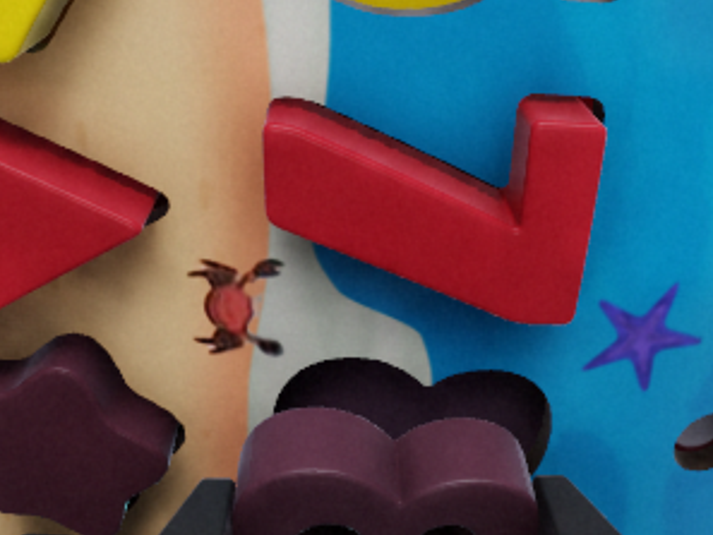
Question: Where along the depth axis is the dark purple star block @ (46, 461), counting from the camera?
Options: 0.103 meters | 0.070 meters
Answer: 0.103 meters

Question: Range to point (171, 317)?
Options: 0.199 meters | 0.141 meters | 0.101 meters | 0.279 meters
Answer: 0.101 meters

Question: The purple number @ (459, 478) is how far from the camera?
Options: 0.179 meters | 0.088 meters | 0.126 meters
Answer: 0.088 meters

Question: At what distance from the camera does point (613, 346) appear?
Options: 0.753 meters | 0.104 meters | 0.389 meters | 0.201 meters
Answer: 0.104 meters

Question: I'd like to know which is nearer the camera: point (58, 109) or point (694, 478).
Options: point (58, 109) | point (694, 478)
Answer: point (58, 109)

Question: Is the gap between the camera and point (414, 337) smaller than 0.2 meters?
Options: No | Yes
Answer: Yes

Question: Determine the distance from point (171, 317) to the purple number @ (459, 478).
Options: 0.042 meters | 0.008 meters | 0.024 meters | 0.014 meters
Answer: 0.042 meters

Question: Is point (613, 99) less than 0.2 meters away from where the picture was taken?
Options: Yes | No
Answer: Yes

